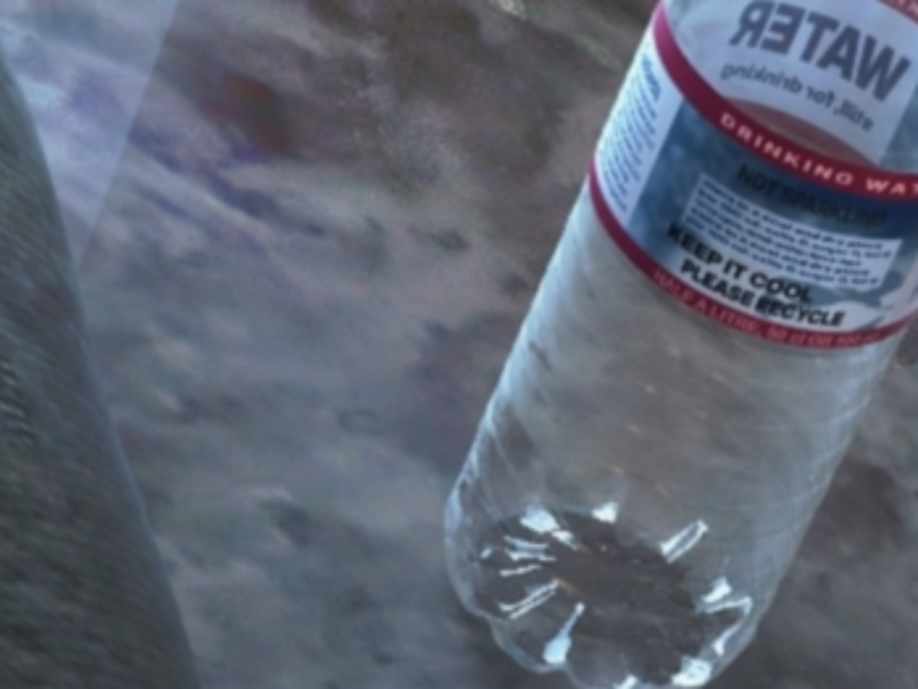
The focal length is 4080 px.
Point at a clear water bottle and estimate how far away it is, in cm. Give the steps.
Pixel: (882, 11)
Opposite edges: (581, 190), (901, 338)
Size in the image = sqrt((901 - 581)**2 + (338 - 190)**2) = 353 px
Real size ~ 6.2 cm
Distance from the camera = focal length * real size / size in the image = 4080 * 6.2 / 353 = 71.7 cm
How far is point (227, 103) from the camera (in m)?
0.86
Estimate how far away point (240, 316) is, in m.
0.81
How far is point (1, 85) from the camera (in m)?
0.64
